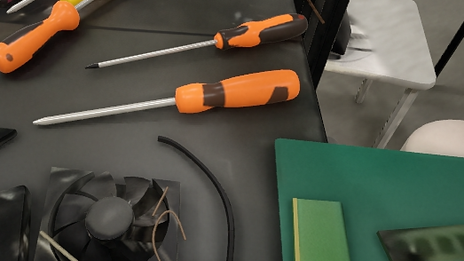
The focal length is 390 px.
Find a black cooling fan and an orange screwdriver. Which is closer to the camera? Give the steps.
Black cooling fan: at (112, 235), depth ≈ 26.4 cm
Orange screwdriver: at (254, 32), depth ≈ 43.2 cm
Compare the depths: 26.4 < 43.2
Closer: black cooling fan
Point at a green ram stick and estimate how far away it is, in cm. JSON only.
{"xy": [457, 245], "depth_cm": 27.1}
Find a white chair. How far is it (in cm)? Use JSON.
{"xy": [386, 43], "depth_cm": 101.8}
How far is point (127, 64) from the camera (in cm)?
42.2
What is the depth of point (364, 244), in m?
0.274
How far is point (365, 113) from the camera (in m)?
1.423
